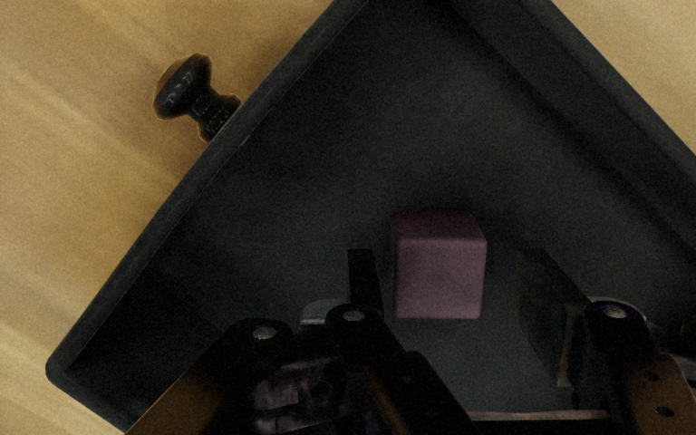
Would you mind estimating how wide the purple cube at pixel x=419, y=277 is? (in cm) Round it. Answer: 3 cm.
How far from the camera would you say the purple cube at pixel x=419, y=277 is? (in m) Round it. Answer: 0.16 m.
